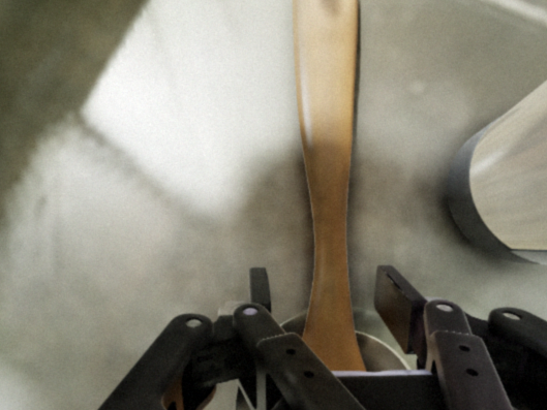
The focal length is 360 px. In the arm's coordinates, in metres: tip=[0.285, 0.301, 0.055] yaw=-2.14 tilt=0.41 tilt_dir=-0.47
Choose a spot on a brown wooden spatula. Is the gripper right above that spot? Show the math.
Brown wooden spatula: pixel (314, 52)
Going straight down, the gripper lands at: (315, 282)
Gap right in the picture ~ 0.003 m
Gap up in the picture ~ 0.121 m
Picture right, in the arm's axes = (cos(yaw), sin(yaw)) = (cos(-2.14), sin(-2.14)) = (-0.539, -0.842)
Picture up, in the arm's axes = (-sin(yaw), cos(yaw)) = (0.842, -0.539)
Move = gap right * picture right + gap up * picture up = 0.003 * (-0.539, -0.842) + 0.121 * (0.842, -0.539) = (0.100, -0.068) m
Goal = tip + move = (0.285, 0.301) + (0.100, -0.068) = (0.385, 0.233) m
Distance to move = sqrt(0.100**2 + (-0.068)**2) = 0.121 m
Lined up (within 0.02 m)? 0.121 >= 0.02, so no
